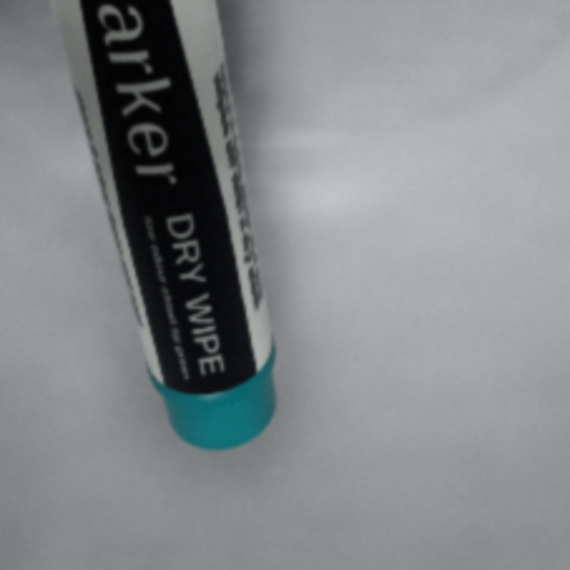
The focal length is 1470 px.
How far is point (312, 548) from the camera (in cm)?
19.0
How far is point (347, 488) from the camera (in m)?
0.193
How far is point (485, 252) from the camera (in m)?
0.197
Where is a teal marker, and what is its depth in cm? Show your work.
Position in the image: (184, 290)
Edges: (90, 156), (235, 117)
Span in the image = √((235 - 90)² + (156 - 117)²) = 150 px
Real span ≈ 1.6 cm
Distance from the camera = focal length × real span / span in the image = 1470 × 1.6 / 150 = 15.7 cm
